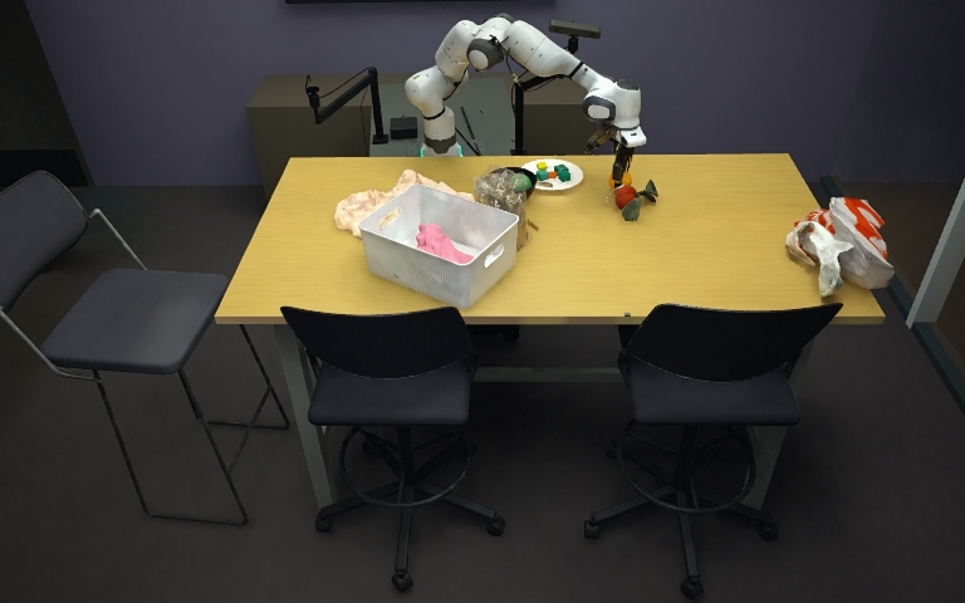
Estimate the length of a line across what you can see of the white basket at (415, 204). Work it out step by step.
Real span ≈ 44.7 cm
Opposite edges: (362, 219), (510, 269)
Span in the image = √((510 - 362)² + (269 - 219)²) = 156 px
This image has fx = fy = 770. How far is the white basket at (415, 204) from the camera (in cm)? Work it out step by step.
Depth = focal length × real span / span in the image = 770 × 44.7 / 156 = 220.6 cm
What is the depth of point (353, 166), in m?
2.804
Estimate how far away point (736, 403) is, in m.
2.194
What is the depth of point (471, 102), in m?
3.472
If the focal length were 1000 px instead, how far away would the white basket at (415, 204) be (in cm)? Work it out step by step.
Depth = focal length × real span / span in the image = 1000 × 44.7 / 156 = 286.5 cm
